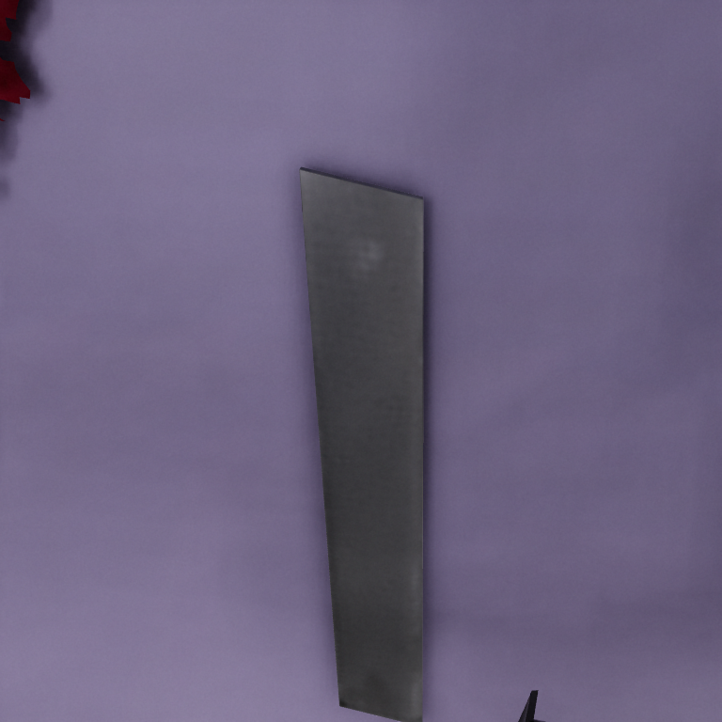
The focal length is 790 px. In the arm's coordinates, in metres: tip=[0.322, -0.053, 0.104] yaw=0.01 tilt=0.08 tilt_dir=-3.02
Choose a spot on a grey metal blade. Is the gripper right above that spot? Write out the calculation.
Grey metal blade: at (384, 581)
Where the gripper would land: (363, 549)
Offset right in the image ≈ 0.004 m
Offset up in the image ≈ -0.007 m
Image right, in the arm's axes = (cos(yaw), sin(yaw)) = (cos(0.01), sin(0.01)) = (1.000, 0.010)
Image up, in the arm's axes = (-sin(yaw), cos(yaw)) = (-0.010, 1.000)
Move = offset right × image right + offset up × image up = 0.004 × (1.000, 0.010) + (-0.007) × (-0.010, 1.000) = (0.004, -0.007) m
New position = tip + move = (0.322, -0.053) + (0.004, -0.007) = (0.326, -0.060) m
Length of the move = √(0.004² + (-0.007)²) = 0.008 m
Lined up (within 0.02 m)? 0.008 < 0.02, so yes
